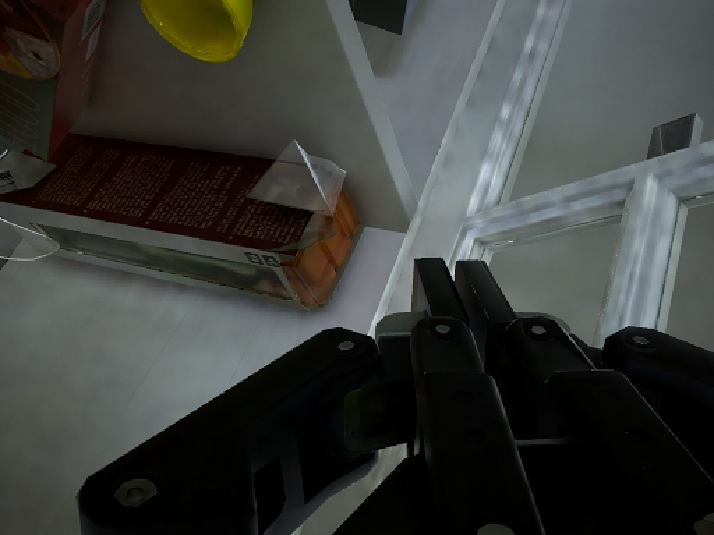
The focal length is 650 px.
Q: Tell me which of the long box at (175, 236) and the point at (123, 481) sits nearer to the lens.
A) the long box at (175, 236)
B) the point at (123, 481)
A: B) the point at (123, 481)
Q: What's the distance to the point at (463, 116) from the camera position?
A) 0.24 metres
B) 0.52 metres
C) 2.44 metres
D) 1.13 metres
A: B) 0.52 metres
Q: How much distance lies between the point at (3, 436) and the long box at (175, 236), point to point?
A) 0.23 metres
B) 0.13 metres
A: A) 0.23 metres
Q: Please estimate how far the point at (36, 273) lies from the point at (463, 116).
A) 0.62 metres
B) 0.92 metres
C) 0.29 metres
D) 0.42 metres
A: D) 0.42 metres
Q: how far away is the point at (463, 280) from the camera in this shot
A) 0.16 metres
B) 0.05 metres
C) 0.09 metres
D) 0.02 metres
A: A) 0.16 metres
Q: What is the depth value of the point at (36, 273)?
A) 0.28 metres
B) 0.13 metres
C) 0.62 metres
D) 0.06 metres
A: C) 0.62 metres
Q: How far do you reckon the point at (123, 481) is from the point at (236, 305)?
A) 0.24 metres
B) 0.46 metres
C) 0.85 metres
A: B) 0.46 metres
